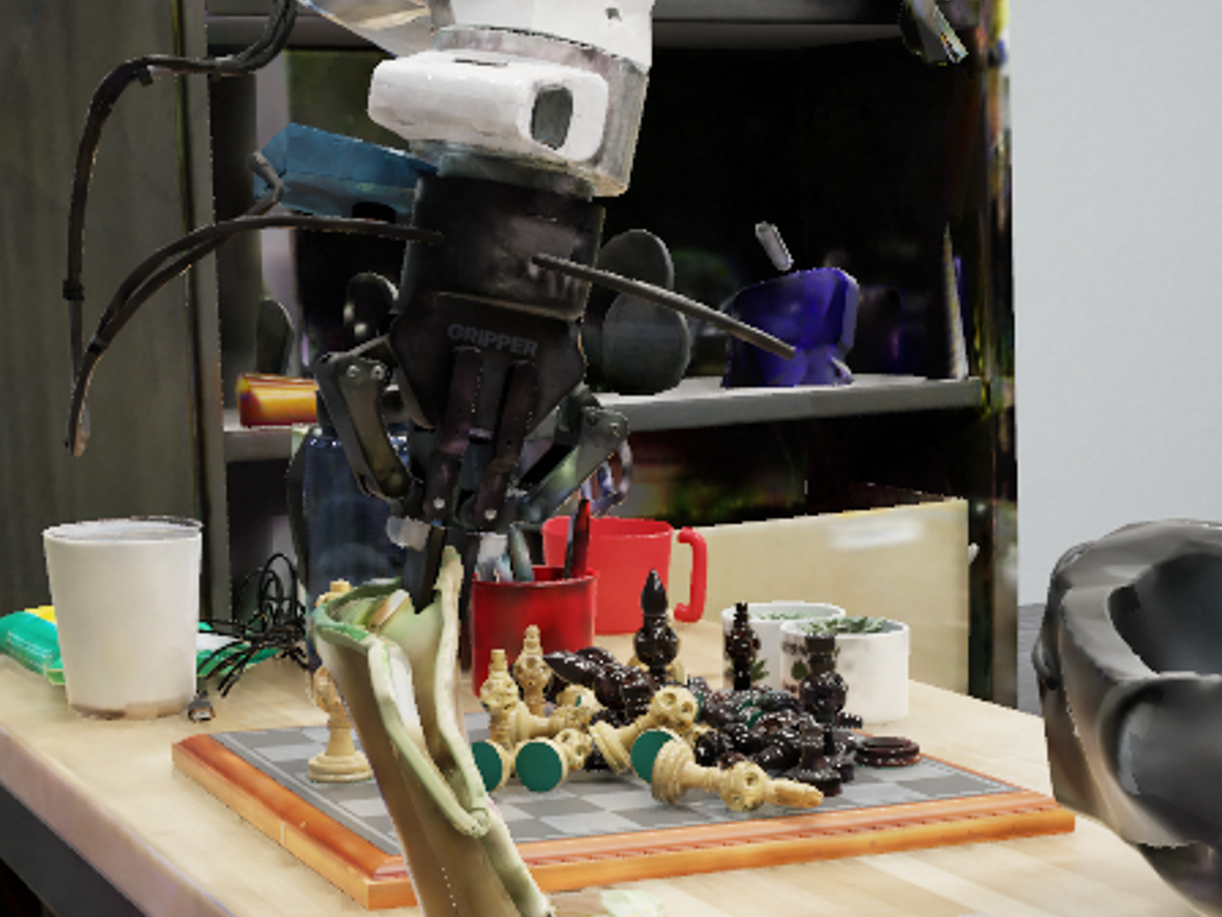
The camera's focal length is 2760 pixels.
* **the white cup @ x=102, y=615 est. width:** 0.3 feet.
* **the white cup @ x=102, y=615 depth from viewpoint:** 5.8 feet.
